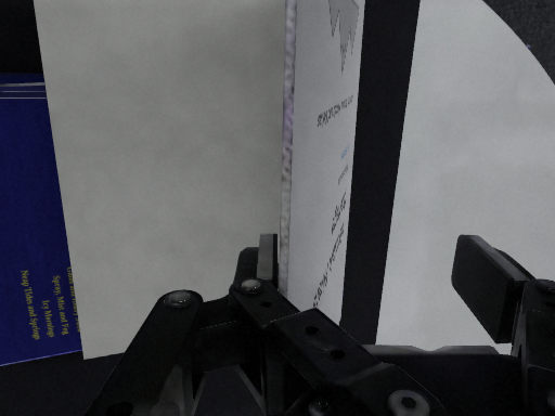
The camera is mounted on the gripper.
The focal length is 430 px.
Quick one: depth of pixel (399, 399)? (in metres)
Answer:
0.068 m
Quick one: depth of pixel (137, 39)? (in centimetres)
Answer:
22.7 cm
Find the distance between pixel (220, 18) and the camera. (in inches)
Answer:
9.3 in
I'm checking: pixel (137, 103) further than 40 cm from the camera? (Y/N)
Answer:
N
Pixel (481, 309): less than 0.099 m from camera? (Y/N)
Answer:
N
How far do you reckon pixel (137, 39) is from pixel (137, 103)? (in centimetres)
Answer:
3.3 cm
